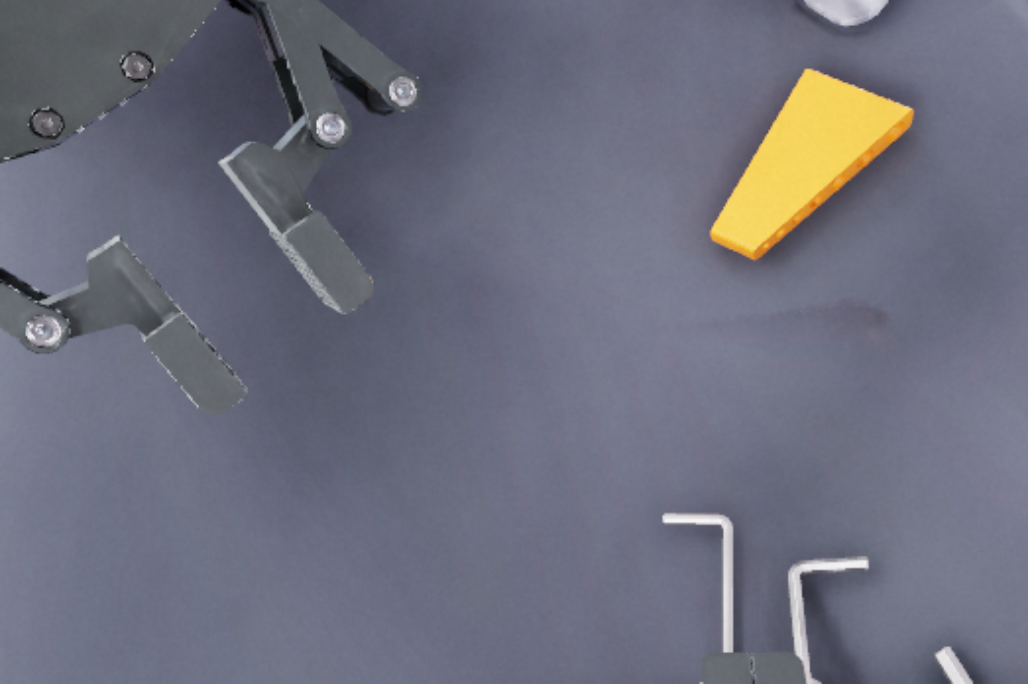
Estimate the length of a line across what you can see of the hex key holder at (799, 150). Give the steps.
Real size ≈ 5.2 cm
Edge pixels: (768, 249), (862, 89)
Size in the image = √((862 − 768)² + (249 − 89)²) = 186 px
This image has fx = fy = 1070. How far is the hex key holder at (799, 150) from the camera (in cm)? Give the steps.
Distance = focal length × real size ÷ size in the image = 1070 × 5.2 ÷ 186 = 29.9 cm
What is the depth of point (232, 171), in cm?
18.5
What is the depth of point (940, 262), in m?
0.283
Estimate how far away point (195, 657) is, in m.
0.268
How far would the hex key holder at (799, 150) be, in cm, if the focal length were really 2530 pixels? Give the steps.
Distance = focal length × real size ÷ size in the image = 2530 × 5.2 ÷ 186 = 70.7 cm
